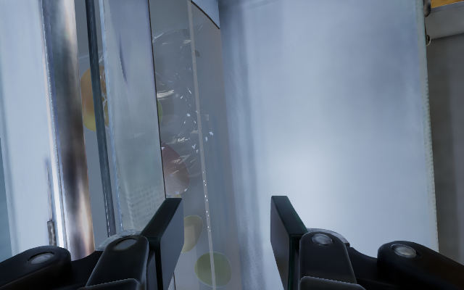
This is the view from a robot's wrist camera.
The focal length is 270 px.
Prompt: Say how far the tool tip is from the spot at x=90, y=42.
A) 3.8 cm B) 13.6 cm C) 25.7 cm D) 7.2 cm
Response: B)

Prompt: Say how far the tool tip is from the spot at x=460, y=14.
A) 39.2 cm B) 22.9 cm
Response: A)

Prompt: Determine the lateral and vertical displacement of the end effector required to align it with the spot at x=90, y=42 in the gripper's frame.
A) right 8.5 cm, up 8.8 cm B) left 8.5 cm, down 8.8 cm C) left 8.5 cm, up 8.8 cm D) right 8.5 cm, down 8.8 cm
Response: C)

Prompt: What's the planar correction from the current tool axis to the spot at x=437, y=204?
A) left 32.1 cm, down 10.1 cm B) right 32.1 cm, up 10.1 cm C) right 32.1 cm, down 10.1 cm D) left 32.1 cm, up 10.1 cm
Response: C)

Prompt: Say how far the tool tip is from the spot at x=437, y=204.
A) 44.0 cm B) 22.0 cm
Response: A)

